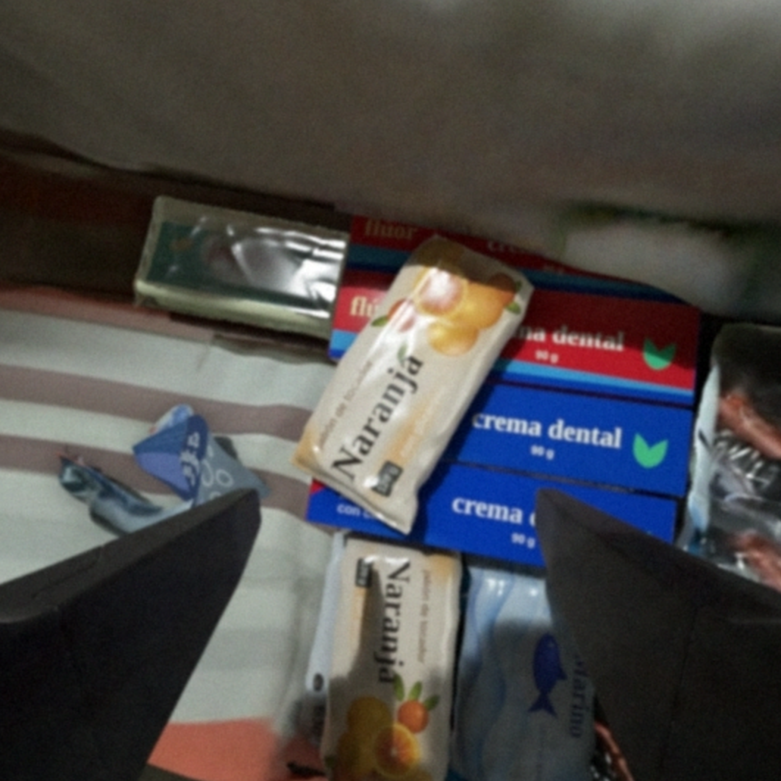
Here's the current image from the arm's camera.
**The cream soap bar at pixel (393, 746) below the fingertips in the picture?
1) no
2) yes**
2

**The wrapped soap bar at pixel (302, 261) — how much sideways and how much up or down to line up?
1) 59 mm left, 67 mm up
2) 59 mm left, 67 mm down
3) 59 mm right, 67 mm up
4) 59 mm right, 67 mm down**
1

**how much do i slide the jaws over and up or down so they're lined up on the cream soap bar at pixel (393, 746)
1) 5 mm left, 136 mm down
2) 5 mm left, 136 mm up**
1

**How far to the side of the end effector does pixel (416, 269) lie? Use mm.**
5 mm right

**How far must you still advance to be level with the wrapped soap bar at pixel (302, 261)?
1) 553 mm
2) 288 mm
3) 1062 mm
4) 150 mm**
4

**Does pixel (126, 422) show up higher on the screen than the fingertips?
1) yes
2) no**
1

